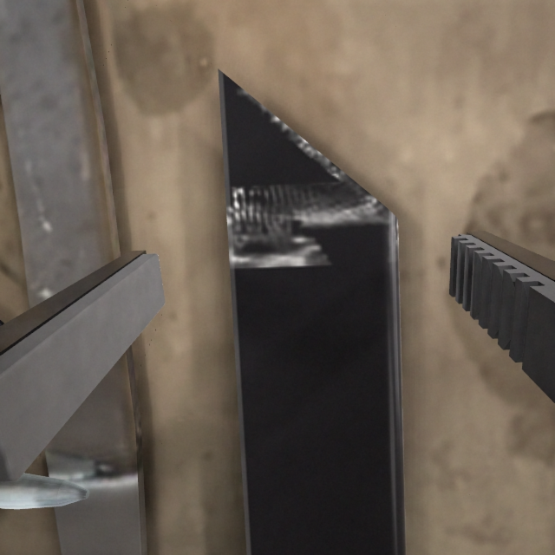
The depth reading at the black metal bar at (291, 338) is 11 cm.
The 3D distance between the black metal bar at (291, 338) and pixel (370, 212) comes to 4 cm.
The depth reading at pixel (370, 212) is 11 cm.
